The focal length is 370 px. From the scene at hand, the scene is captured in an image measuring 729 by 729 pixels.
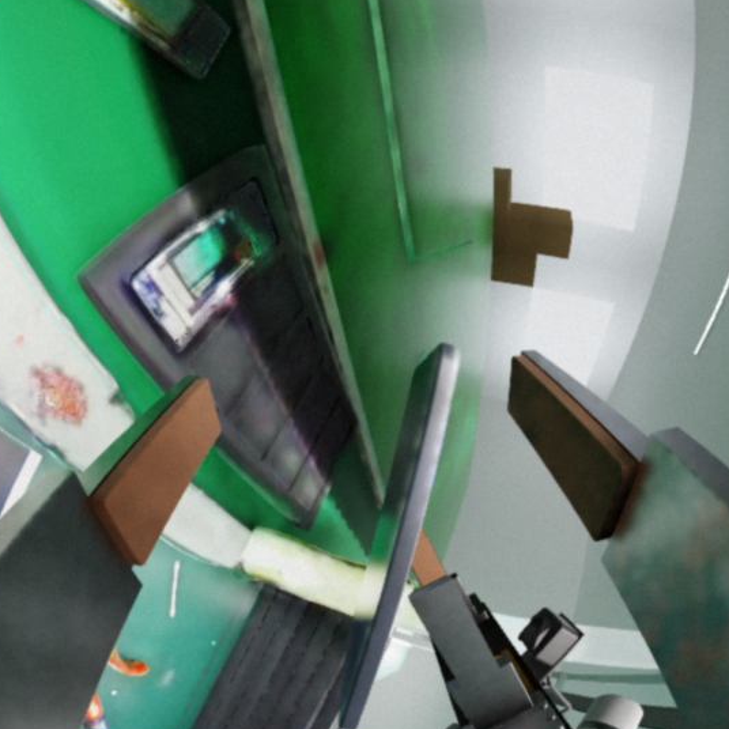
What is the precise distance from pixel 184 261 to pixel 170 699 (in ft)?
1.694

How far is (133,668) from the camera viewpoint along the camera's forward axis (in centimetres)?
22.6

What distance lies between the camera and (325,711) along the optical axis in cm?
35.2

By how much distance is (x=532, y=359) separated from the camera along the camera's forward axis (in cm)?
7.8

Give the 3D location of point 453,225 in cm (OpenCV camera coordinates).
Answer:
(30.2, -47.8, 118.3)

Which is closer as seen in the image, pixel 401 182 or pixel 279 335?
pixel 279 335

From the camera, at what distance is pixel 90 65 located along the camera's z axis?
0.157 metres

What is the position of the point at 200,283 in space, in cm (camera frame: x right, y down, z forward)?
(-14.3, -7.1, 29.8)

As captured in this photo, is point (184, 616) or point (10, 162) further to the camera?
point (184, 616)

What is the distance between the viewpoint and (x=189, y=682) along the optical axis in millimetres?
320

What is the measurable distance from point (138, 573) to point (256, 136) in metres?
0.460

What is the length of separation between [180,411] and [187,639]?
1.452 ft

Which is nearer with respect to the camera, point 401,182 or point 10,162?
point 10,162

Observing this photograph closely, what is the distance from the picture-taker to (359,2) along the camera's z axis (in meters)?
0.400

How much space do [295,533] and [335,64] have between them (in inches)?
29.29

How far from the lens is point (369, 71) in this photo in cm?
48.6

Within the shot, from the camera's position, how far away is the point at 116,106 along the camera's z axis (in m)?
0.193

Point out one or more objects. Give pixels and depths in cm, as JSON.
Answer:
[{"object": "dark grey tray", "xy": [256, 346], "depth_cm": 39.6}, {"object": "open phone", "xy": [193, 282], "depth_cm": 29.0}]
